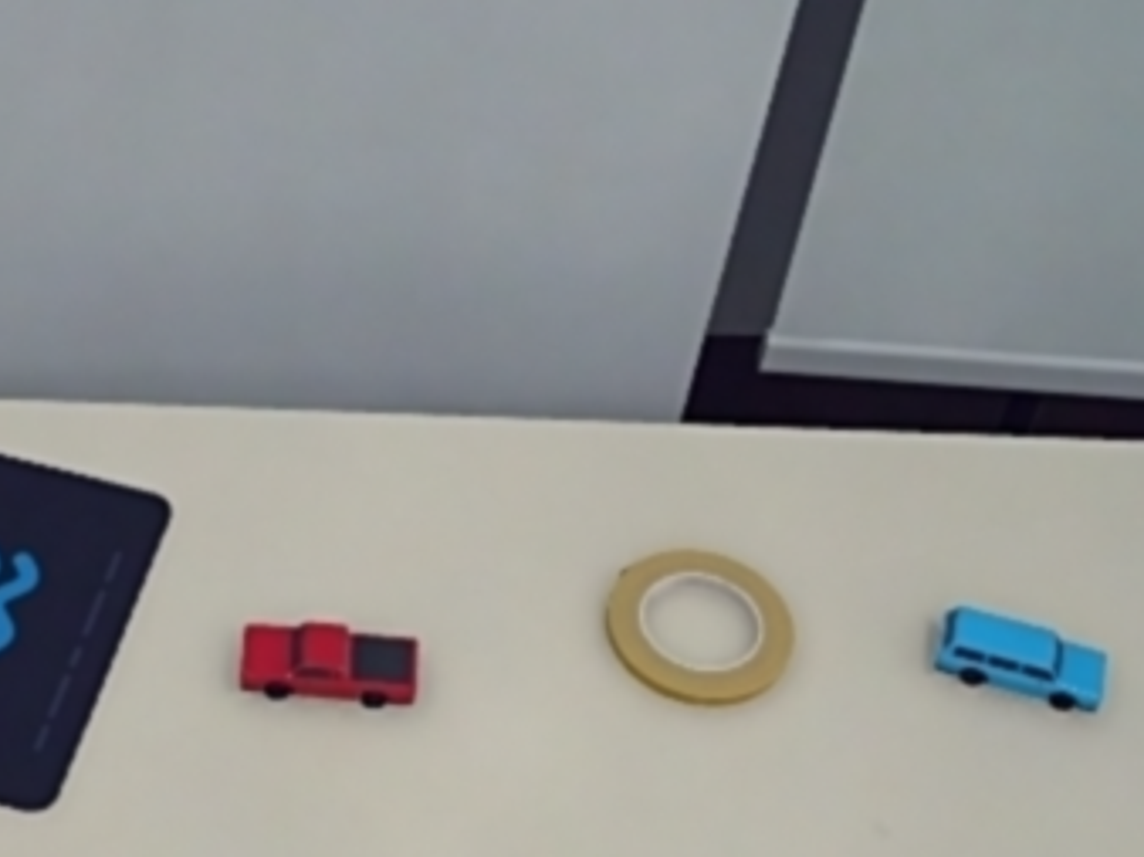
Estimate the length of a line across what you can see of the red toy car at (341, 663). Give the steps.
True size ≈ 10.4 cm
Opposite edges: (243, 656), (415, 669)
Size in the image = √((415 - 243)² + (669 - 656)²) = 172 px
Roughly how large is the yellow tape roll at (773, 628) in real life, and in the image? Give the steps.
True size ≈ 11.5 cm
Opposite edges: (609, 598), (787, 657)
Size in the image = √((787 - 609)² + (657 - 598)²) = 188 px
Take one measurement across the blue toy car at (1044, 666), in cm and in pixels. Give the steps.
True size ≈ 10.3 cm
Opposite edges: (938, 638), (1103, 682)
Size in the image = √((1103 - 938)² + (682 - 638)²) = 171 px
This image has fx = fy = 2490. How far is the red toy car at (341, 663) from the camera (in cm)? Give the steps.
Depth = focal length × true size / size in the image = 2490 × 10.4 / 172 = 150.6 cm
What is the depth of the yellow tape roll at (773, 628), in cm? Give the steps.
Depth = focal length × true size / size in the image = 2490 × 11.5 / 188 = 152.3 cm
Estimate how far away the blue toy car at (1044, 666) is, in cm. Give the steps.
Depth = focal length × true size / size in the image = 2490 × 10.3 / 171 = 150.0 cm
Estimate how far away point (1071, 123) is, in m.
1.690
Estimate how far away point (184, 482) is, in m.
1.614
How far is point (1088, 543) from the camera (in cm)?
163.4
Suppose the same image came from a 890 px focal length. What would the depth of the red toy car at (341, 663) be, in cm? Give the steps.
Depth = focal length × true size / size in the image = 890 × 10.4 / 172 = 53.8 cm
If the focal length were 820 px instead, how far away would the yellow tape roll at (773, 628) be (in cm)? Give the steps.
Depth = focal length × true size / size in the image = 820 × 11.5 / 188 = 50.2 cm
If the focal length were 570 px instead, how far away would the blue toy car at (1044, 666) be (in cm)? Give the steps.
Depth = focal length × true size / size in the image = 570 × 10.3 / 171 = 34.3 cm
